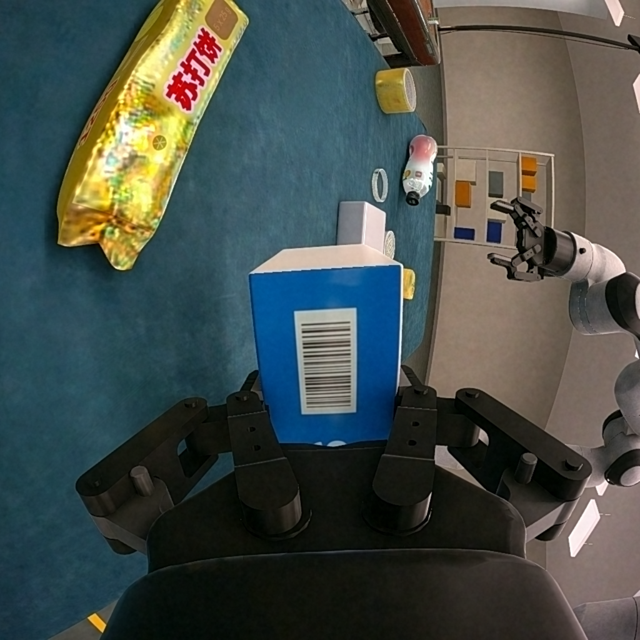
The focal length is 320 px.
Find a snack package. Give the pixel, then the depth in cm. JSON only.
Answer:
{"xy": [119, 206], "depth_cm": 12.6}

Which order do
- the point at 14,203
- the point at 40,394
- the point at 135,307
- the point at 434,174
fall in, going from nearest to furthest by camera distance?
the point at 14,203, the point at 40,394, the point at 135,307, the point at 434,174

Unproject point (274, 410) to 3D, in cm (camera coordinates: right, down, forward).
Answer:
(-1.8, 3.5, 12.0)

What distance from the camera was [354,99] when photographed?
403mm

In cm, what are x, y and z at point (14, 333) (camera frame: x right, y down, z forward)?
(-16.4, 0.7, 11.5)

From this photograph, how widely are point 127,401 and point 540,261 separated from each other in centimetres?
59.6

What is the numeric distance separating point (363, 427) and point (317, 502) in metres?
0.063

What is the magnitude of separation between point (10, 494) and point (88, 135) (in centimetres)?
21.0

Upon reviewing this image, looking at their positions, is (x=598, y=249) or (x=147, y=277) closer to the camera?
(x=147, y=277)

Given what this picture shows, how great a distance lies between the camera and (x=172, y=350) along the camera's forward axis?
22.0 centimetres

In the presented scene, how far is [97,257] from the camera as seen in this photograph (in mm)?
157

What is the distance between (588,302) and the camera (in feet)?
1.399

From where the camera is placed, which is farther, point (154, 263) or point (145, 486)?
point (154, 263)

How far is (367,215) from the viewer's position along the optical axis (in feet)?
1.309

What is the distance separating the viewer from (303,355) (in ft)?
0.370

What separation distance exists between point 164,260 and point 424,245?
0.875 meters

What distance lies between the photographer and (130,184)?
126mm

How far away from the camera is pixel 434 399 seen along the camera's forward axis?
10.3 centimetres
